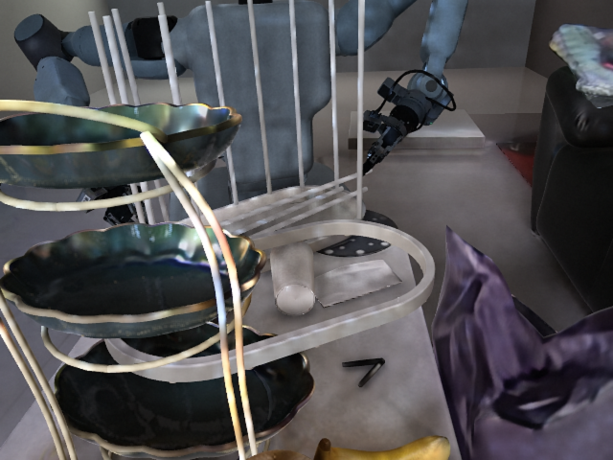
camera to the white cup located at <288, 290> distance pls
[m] 0.676
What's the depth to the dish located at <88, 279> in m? 0.445
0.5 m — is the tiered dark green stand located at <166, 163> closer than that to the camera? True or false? true
